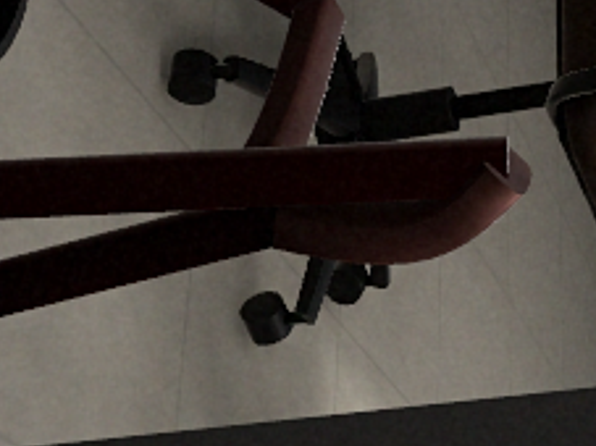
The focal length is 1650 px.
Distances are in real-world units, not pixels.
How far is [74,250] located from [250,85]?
0.92 meters

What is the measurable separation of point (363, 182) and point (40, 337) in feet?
2.34

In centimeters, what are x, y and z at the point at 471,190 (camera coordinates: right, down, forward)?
(9.1, -1.7, 85.8)

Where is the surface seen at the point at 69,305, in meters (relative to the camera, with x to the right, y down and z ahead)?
(-0.213, 0.078, 1.573)

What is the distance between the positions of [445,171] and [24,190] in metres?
0.22

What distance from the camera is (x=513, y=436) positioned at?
19.00 inches

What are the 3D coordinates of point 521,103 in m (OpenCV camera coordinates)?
(0.267, -0.143, 1.959)

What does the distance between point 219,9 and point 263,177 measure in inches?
45.98

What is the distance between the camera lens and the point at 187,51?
183.4 cm

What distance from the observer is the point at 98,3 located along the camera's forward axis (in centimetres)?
171.5

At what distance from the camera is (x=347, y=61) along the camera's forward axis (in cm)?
203.2

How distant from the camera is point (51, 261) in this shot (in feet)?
3.08

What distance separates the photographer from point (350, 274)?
86.81 inches

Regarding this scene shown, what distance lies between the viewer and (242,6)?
2.09 meters

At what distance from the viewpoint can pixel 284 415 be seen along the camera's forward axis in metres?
2.04

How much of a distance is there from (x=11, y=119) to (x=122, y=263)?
62.5 cm

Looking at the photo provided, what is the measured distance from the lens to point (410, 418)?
0.50 m
